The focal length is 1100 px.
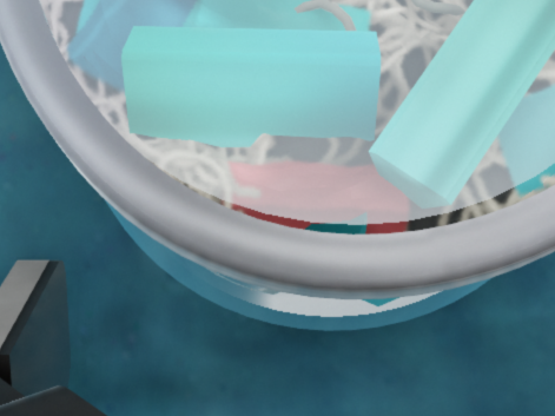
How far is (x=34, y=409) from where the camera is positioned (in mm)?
113

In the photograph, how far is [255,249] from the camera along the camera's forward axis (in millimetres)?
134

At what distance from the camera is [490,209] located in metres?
0.15

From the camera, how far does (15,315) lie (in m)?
0.15

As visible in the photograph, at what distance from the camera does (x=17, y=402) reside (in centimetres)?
11.4

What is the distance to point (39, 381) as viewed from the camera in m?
0.16

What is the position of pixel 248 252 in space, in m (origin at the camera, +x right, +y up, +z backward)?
(-0.004, -0.005, -0.133)

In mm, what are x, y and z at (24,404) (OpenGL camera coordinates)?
(-26, -20, -114)

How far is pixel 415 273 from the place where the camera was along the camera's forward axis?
0.435 ft

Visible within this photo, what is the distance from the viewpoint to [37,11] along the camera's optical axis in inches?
5.56

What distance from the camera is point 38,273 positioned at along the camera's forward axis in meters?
0.17

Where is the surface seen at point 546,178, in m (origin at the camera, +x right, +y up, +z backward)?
(0.037, 0.004, -0.152)
